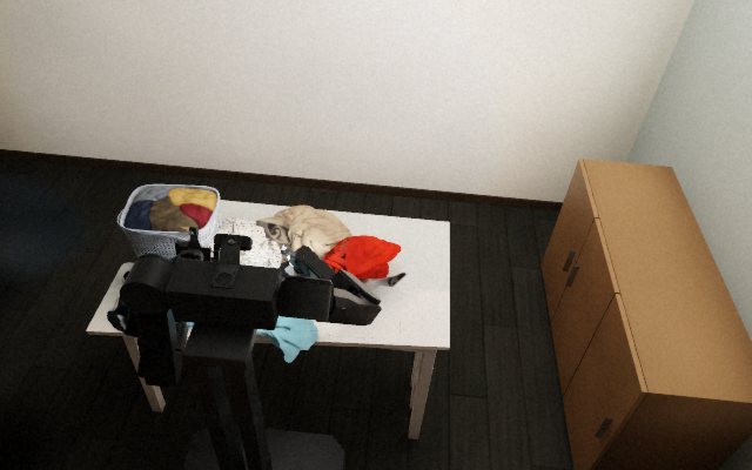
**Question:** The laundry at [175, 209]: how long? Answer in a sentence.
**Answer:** I'd guess 0.31 m.

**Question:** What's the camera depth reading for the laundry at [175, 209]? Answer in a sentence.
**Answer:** The camera is 2.19 m from the laundry at [175, 209].

